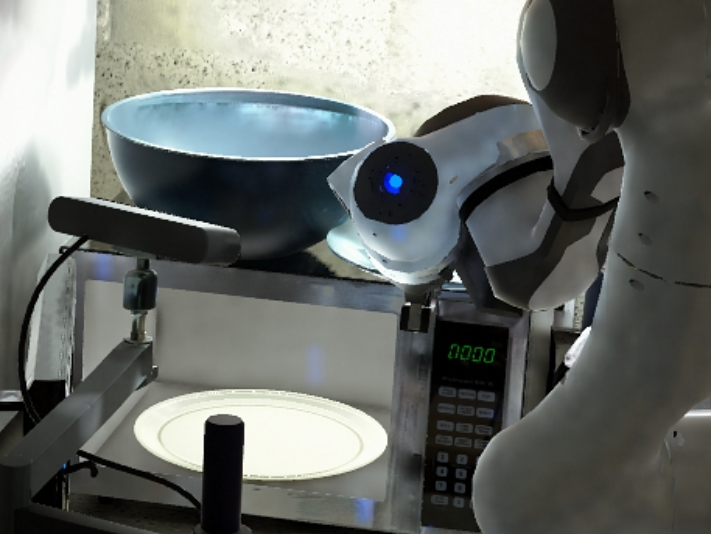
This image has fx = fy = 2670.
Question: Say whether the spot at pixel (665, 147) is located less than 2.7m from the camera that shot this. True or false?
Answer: true

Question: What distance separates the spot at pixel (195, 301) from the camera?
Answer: approximately 2.97m

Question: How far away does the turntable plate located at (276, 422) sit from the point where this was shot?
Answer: approximately 2.86m

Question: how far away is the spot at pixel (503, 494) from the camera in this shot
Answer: approximately 1.88m

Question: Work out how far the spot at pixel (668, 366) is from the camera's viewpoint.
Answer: approximately 1.83m

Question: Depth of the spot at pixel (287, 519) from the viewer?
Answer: approximately 2.69m

